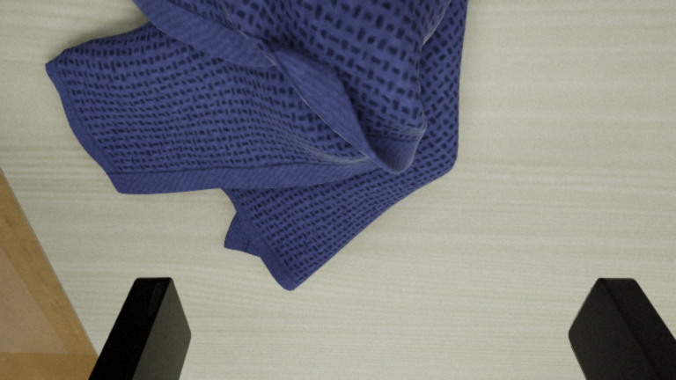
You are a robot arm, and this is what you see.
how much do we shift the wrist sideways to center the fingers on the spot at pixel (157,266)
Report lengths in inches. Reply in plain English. 5.0 inches to the left, more or less.
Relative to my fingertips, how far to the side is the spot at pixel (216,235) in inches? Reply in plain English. My estimate is 3.3 inches to the left.
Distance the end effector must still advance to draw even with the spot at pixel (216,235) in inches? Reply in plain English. 4.9 inches in the pointing direction.
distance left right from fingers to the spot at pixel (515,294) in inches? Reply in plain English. It comes to 4.5 inches to the right.
